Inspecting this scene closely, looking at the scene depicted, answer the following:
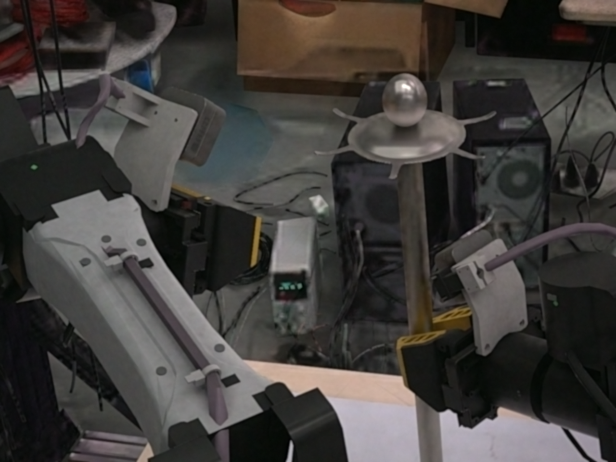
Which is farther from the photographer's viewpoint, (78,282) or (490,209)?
(490,209)

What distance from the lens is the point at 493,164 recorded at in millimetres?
2663

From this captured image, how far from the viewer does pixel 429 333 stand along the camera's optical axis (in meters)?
1.052

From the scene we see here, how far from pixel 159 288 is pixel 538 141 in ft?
6.623

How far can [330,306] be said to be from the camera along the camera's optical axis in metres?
2.798

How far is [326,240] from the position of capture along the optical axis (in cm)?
303.1

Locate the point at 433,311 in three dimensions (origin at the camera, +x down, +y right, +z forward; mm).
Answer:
(152, 239, 2626)

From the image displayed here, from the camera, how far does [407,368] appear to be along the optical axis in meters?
1.052

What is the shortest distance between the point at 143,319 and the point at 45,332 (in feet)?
5.439

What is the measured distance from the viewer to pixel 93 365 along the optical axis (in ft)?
7.143

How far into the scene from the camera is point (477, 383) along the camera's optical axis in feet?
3.309

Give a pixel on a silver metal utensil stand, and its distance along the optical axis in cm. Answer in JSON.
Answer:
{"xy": [390, 142], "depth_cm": 97.5}

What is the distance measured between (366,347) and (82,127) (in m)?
1.914

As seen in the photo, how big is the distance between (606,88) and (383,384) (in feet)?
4.512

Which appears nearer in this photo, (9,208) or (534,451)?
(9,208)

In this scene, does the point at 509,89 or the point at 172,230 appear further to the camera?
the point at 509,89

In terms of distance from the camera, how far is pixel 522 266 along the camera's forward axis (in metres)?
2.762

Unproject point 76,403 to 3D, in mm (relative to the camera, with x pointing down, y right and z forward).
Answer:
(320, -430, 2577)
